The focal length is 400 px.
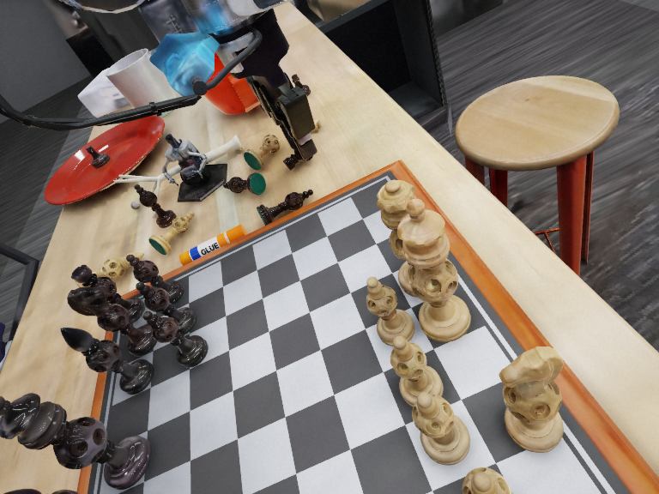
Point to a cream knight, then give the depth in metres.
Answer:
(539,392), 0.188 metres

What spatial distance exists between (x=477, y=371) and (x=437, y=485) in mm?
74

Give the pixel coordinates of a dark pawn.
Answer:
[191,354]

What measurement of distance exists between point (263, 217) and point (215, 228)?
96mm

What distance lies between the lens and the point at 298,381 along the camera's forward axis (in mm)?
309

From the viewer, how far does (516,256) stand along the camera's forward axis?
13.25 inches

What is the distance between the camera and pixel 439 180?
42.9 cm

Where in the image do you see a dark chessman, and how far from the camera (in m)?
(43, 418), 0.249 m

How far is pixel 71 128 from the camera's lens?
0.976 ft

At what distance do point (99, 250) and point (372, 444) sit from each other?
1.683 ft

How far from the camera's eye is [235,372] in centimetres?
33.6

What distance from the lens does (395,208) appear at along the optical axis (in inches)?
10.05

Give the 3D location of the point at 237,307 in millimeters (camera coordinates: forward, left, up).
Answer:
(385, 88, -58)

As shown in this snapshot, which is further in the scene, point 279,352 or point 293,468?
point 279,352

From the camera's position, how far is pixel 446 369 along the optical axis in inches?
10.80

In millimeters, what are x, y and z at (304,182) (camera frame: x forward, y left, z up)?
(518, 33, 83)

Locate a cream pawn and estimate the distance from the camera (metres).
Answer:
(414, 383), 0.255 metres

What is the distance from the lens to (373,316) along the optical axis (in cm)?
32.3

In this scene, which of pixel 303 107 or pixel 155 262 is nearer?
pixel 303 107

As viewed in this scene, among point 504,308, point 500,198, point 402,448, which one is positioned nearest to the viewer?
point 402,448

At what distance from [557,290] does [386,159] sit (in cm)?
25.2
